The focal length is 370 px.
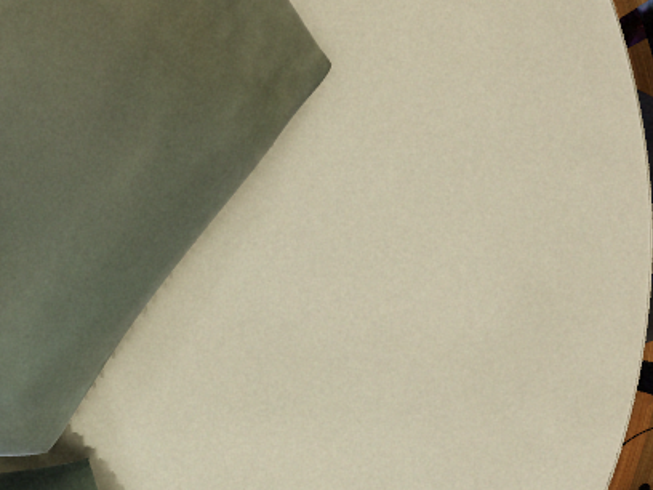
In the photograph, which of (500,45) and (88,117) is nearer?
(88,117)

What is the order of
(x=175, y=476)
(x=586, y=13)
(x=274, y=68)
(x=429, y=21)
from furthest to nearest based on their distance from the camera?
(x=586, y=13) > (x=429, y=21) > (x=175, y=476) > (x=274, y=68)

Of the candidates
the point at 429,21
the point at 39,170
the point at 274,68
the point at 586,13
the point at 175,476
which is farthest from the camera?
the point at 586,13

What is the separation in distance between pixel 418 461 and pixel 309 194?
18.9 centimetres

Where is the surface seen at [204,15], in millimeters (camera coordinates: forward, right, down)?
(105, -45, -79)

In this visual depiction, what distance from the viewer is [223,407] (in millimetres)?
201

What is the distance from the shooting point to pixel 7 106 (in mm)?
62

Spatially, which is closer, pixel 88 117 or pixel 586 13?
pixel 88 117

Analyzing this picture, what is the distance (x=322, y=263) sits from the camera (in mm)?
208

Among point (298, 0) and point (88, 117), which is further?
point (298, 0)

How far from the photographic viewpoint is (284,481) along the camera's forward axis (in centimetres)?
20.4

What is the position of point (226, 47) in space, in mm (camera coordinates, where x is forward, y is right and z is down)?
(121, -39, -74)

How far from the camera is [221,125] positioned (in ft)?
0.444

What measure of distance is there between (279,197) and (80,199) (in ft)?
0.402

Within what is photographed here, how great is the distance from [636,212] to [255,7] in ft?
1.138

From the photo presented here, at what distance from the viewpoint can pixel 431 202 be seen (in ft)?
0.704

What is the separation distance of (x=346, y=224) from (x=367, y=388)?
0.099 m

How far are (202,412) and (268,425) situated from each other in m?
0.040

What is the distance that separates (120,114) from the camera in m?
0.092

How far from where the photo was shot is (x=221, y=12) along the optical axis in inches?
4.44

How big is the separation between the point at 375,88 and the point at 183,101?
0.137 metres

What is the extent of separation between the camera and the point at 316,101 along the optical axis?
0.208 metres

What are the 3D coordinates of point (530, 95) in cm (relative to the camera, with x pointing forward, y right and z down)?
(22.4, 15.2, -10.7)
